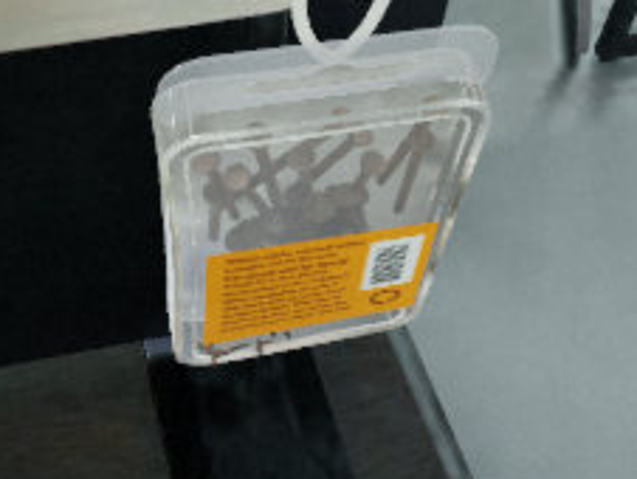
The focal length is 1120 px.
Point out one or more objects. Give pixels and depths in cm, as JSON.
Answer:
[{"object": "clear pack", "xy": [334, 198], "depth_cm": 22.7}]

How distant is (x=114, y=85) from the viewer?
398 mm

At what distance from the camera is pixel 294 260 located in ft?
0.780

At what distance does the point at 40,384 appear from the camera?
539mm

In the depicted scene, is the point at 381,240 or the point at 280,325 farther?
the point at 280,325

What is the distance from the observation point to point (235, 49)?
15.63 inches

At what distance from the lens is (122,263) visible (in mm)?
492

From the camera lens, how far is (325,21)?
39.4cm

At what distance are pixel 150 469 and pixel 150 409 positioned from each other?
1.15 inches

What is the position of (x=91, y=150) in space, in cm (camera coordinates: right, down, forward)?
(-8.4, -3.3, 42.5)

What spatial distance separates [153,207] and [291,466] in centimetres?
14.0

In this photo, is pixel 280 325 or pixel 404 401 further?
pixel 404 401

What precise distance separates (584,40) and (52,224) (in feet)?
4.501

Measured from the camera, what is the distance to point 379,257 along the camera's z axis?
0.808 feet

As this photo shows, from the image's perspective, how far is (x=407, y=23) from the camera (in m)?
0.403

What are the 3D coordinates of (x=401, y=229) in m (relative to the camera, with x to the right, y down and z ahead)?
(0.018, -0.002, 0.237)

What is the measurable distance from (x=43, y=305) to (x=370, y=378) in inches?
6.28
